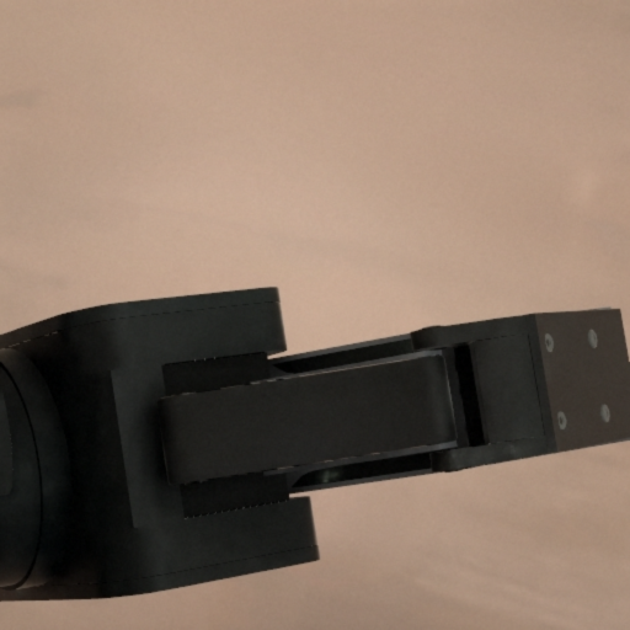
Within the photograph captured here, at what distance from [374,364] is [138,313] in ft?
0.146

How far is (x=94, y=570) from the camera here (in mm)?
335

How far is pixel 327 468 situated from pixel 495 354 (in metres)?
0.045

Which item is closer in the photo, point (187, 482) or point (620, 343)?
point (187, 482)

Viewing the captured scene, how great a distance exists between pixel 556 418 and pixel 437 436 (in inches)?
0.94

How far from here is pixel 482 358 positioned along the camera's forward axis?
0.331 metres

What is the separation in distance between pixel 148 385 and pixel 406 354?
48mm

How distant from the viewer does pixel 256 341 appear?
1.134 feet

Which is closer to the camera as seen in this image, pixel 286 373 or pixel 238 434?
pixel 238 434

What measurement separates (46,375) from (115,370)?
20mm

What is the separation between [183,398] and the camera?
327 mm

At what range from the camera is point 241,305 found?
34.5 centimetres

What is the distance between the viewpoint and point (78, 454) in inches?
13.25

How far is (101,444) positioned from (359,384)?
49 millimetres

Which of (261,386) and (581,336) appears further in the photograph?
(581,336)

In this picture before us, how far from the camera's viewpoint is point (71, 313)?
33.5 cm

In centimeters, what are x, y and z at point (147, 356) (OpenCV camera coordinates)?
(-3.1, 0.8, 33.4)

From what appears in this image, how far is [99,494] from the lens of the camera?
13.11 inches

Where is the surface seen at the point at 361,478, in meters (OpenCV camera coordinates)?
(0.009, 0.032, 0.352)

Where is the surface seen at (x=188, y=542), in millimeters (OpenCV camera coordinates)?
(-23, 41, 333)

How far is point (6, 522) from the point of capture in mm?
335
